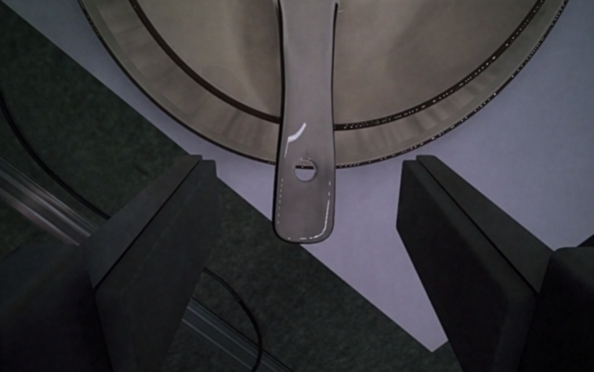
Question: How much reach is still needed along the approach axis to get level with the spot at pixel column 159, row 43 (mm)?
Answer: 22 mm.

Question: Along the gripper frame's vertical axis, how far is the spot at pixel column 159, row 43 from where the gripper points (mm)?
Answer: Up 33 mm.

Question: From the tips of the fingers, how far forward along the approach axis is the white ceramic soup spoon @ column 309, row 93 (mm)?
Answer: 22 mm.

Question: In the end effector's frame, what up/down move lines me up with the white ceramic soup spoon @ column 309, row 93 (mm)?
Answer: Up 20 mm.

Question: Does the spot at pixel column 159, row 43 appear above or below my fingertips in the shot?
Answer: Above.

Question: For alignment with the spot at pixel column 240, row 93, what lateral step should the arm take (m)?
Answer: Left 0.019 m.

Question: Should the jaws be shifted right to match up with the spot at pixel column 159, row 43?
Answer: No.

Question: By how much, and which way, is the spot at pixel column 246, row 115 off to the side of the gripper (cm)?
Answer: Left 2.5 cm.

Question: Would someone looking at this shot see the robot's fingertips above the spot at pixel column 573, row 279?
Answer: Yes.

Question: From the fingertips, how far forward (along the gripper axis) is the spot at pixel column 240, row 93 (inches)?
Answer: 1.1 in.

